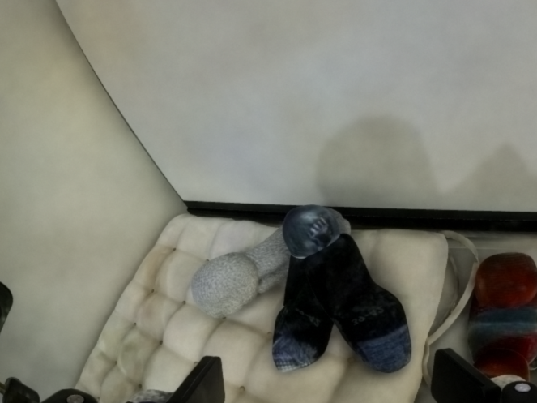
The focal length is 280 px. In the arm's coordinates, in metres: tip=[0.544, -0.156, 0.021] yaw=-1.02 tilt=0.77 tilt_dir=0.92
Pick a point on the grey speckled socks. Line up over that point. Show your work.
Grey speckled socks: pixel (262, 267)
Spot straight below the gripper: (366, 396)
Gap right in the picture ≈ -0.083 m
Gap up in the picture ≈ 0.127 m
Picture right, in the arm's axes = (cos(yaw), sin(yaw)) = (cos(-1.02), sin(-1.02)) = (0.523, -0.852)
Picture up, in the arm's axes = (-sin(yaw), cos(yaw)) = (0.852, 0.523)
Move = gap right * picture right + gap up * picture up = -0.083 * (0.523, -0.852) + 0.127 * (0.852, 0.523) = (0.065, 0.137) m
Target = tip + move = (0.544, -0.156) + (0.065, 0.137) = (0.609, -0.019) m
Distance to move = sqrt(0.065^2 + 0.137^2) = 0.152 m
Already lined up (within 0.02 m)? 0.152 >= 0.02, so no
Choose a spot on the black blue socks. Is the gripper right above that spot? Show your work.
Black blue socks: pixel (367, 310)
Spot straight below the gripper: (366, 396)
Gap right in the picture ≈ 0.010 m
Gap up in the picture ≈ 0.066 m
Picture right, in the arm's axes = (cos(yaw), sin(yaw)) = (cos(-1.02), sin(-1.02)) = (0.523, -0.852)
Picture up, in the arm's axes = (-sin(yaw), cos(yaw)) = (0.852, 0.523)
Move = gap right * picture right + gap up * picture up = 0.010 * (0.523, -0.852) + 0.066 * (0.852, 0.523) = (0.061, 0.026) m
Target = tip + move = (0.544, -0.156) + (0.061, 0.026) = (0.605, -0.130) m
Distance to move = sqrt(0.061^2 + 0.026^2) = 0.066 m
Lined up (within 0.02 m)? 0.066 >= 0.02, so no
